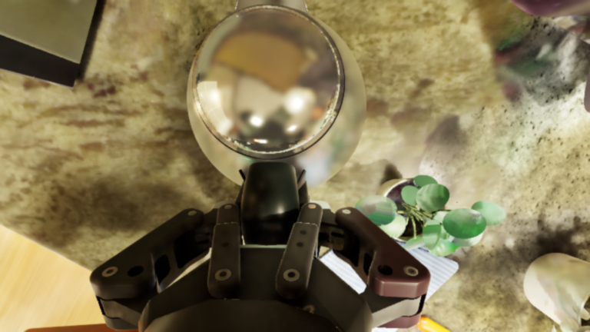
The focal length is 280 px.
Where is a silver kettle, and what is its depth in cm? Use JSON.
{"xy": [273, 87], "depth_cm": 12.9}
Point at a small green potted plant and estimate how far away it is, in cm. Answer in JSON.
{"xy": [419, 199], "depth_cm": 26.9}
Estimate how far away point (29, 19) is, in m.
0.31
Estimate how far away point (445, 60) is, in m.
0.40
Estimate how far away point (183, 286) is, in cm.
11.0
